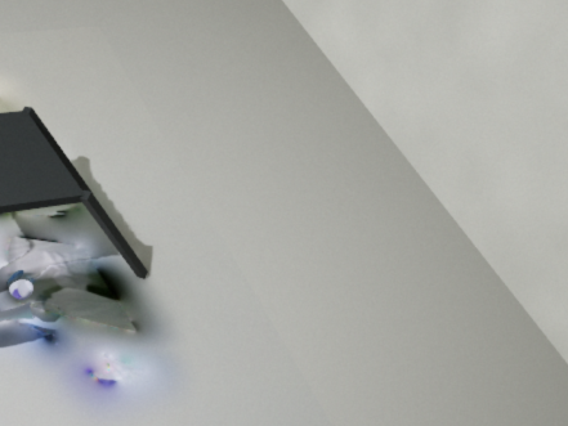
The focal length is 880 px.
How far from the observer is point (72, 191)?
248.9cm

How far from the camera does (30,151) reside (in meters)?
2.549

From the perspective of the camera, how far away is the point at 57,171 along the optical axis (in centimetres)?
252.3

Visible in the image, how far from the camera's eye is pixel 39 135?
102.49 inches

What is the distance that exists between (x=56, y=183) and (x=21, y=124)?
0.862 feet

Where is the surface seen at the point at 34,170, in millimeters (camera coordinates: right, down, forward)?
(-730, -124, 2501)

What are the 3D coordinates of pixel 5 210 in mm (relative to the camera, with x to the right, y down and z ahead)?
(-781, -8, 2397)

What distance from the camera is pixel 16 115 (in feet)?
8.648

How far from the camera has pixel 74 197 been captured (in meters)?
2.480

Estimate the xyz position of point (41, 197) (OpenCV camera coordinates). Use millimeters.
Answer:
(-690, -44, 2439)

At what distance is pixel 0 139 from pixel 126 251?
1.716ft

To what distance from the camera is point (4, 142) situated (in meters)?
2.545

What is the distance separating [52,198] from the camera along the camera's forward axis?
2447 millimetres

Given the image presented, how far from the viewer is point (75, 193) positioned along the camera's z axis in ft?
8.152
